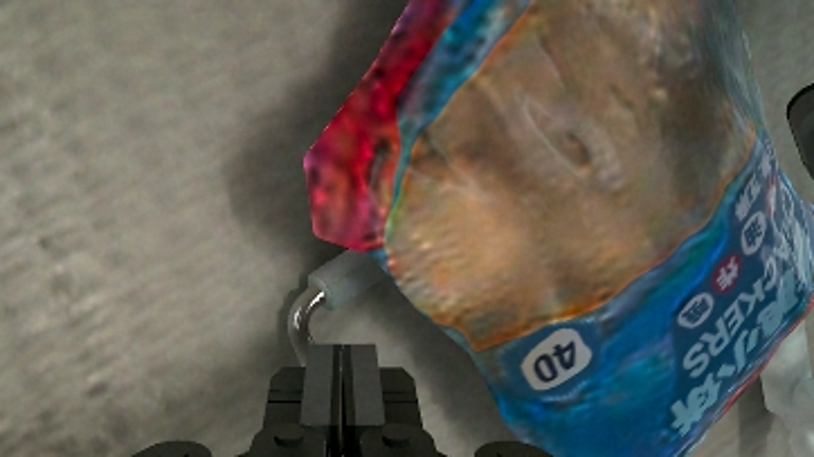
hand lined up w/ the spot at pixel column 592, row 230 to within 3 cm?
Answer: no
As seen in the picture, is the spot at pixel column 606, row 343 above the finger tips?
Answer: Yes.
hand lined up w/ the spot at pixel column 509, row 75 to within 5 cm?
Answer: no
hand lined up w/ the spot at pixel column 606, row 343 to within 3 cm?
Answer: no
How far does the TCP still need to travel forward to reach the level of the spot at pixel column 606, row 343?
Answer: Roughly 2.5 cm ahead of the tips.
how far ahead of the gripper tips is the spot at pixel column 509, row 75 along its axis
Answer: 1.6 cm or so.
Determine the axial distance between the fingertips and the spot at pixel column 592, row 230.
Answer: 1.8 cm in the pointing direction.
